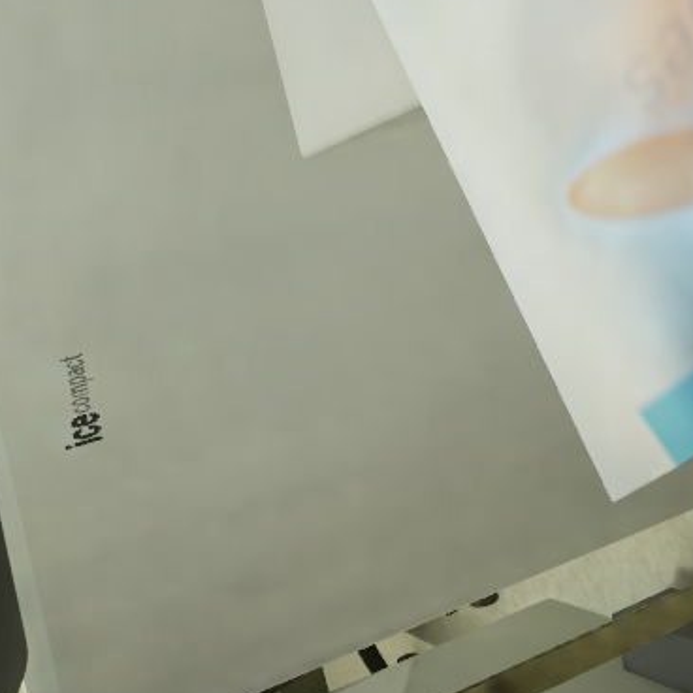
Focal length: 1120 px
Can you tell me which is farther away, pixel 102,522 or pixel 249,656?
pixel 249,656
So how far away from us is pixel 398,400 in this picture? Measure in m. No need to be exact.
0.52 metres
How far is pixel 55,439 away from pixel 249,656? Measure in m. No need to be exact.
0.20 metres
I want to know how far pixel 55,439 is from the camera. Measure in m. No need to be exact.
0.44 metres
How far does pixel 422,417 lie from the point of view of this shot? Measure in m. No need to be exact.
0.53 metres
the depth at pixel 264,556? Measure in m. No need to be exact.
0.54 metres
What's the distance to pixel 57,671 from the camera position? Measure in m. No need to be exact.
0.51 metres
